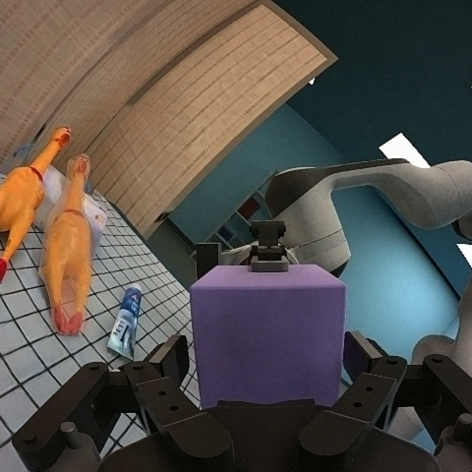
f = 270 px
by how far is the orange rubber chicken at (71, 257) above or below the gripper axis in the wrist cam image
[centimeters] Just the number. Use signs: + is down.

-3.0

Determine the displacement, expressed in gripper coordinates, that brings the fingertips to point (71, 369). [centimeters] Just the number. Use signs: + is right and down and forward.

[-23.9, 10.3, 10.0]

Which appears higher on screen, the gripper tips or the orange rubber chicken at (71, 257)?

the orange rubber chicken at (71, 257)

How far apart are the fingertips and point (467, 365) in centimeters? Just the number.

41.7

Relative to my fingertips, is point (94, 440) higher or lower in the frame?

lower

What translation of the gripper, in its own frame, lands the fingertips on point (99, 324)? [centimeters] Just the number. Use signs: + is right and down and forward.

[-26.1, 8.1, 21.1]

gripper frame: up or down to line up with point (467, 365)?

down

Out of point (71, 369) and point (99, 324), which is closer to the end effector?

point (71, 369)

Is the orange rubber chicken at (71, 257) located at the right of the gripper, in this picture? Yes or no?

no

